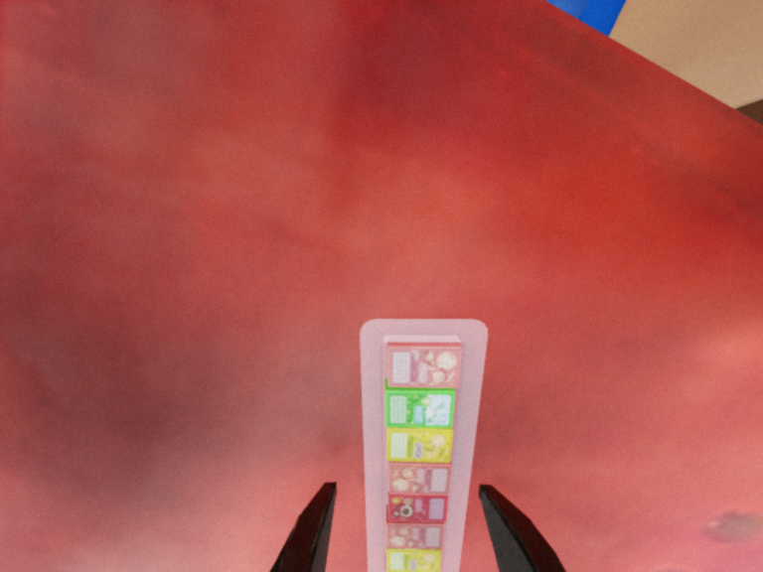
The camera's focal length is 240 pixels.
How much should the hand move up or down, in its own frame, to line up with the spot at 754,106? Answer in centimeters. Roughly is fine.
up: 15

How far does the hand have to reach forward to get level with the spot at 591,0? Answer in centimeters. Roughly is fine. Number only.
14

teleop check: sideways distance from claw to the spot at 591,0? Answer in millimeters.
right: 146

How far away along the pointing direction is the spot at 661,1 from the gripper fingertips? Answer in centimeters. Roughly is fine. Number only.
10

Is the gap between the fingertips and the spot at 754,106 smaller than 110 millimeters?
No.

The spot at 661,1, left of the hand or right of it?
right

